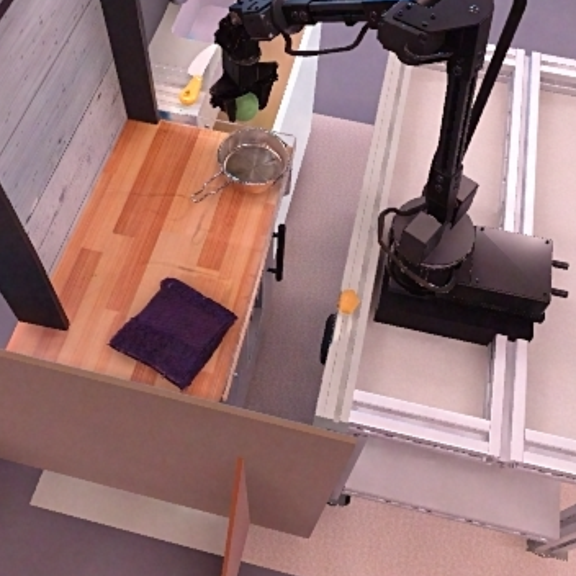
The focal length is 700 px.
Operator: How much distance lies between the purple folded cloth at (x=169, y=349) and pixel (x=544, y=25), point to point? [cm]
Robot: Roughly 154.0 cm in a straight line.
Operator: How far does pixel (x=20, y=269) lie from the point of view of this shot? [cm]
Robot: It's roughly 71.7 cm from the lens.
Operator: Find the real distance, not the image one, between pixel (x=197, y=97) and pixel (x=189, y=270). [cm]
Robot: Around 26.4 cm, point to point.
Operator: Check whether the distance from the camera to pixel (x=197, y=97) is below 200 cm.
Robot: yes
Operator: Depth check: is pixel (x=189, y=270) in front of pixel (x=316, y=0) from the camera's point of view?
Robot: no
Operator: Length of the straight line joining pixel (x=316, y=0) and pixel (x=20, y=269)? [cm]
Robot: About 40.8 cm.
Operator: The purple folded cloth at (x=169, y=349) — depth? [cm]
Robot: 81.7 cm from the camera.
